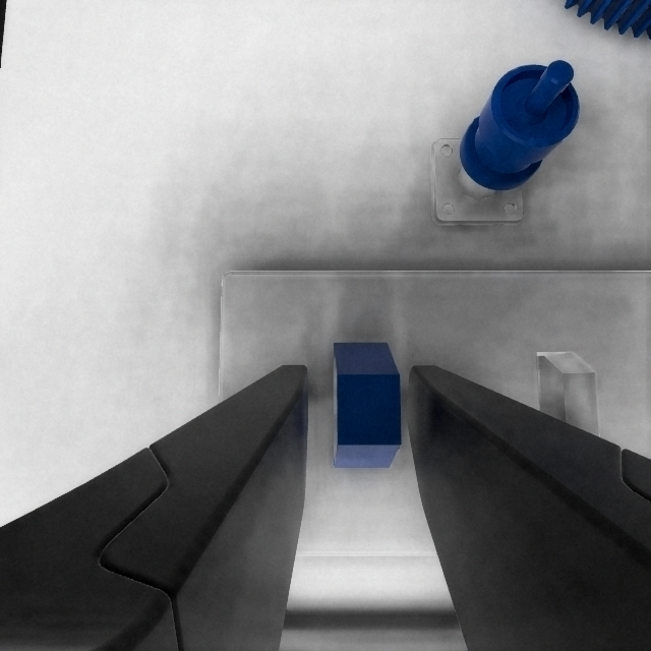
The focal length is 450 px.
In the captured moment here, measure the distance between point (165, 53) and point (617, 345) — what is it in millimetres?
108

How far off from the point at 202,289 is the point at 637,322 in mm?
82

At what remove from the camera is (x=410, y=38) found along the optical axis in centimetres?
9.7

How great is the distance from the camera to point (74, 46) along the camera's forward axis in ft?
0.32

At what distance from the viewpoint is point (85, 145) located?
0.09 meters

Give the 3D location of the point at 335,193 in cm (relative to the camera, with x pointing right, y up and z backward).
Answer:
(0.2, 2.7, -9.3)

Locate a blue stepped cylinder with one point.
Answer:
(509, 156)

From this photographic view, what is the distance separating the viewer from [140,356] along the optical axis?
0.291 feet

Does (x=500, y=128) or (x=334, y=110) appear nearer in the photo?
(x=500, y=128)

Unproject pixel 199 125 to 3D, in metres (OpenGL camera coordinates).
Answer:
(-0.026, 0.042, -0.094)

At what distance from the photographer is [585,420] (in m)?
0.08

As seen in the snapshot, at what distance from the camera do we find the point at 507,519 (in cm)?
4.0

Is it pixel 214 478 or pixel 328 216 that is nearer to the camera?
pixel 214 478

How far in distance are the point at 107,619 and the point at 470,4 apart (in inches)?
4.75

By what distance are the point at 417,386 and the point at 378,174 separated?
48 mm

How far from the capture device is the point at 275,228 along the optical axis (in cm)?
9.2

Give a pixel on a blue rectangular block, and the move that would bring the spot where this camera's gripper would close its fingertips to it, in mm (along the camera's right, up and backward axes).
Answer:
[359, 391], offset (-1, 3, 13)

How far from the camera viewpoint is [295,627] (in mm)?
82
